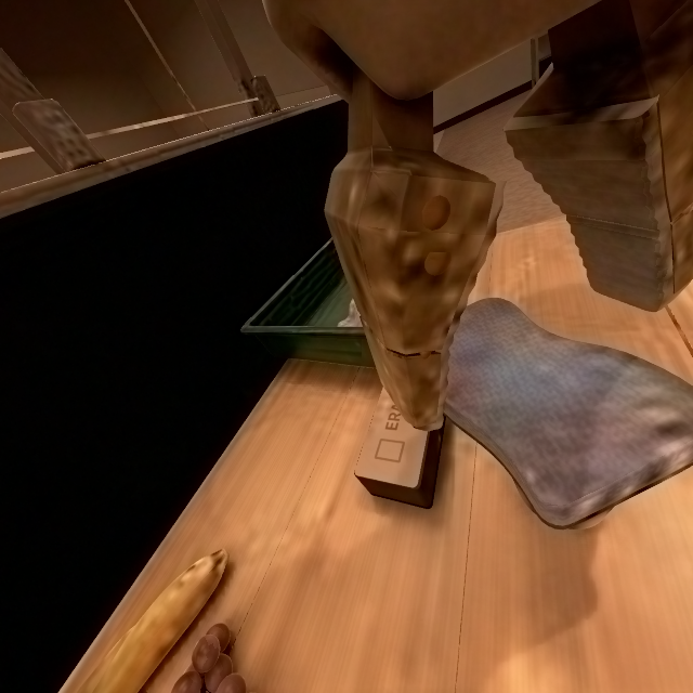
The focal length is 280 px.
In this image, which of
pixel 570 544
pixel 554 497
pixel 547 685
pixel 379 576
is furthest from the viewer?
pixel 379 576

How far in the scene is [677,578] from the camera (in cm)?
14.4

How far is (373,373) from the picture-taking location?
1.160ft

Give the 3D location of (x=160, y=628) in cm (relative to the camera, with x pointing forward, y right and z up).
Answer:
(20.6, -13.7, -20.8)

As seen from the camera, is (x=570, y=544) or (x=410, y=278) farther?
(x=570, y=544)

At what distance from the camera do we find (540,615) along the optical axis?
15.4 centimetres

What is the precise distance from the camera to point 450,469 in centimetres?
23.0

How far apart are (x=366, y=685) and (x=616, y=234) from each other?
25.9cm

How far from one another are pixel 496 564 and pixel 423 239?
0.697 feet

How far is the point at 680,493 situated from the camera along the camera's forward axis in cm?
16.6

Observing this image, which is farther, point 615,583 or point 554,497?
point 615,583

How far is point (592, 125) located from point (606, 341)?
258 millimetres

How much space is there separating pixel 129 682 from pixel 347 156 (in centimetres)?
34.7

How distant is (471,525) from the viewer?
0.20 meters

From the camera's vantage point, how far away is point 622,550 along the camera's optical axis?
0.16m

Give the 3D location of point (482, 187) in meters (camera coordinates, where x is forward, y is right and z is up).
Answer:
(0.061, 0.029, 0.034)

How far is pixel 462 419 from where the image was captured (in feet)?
0.42
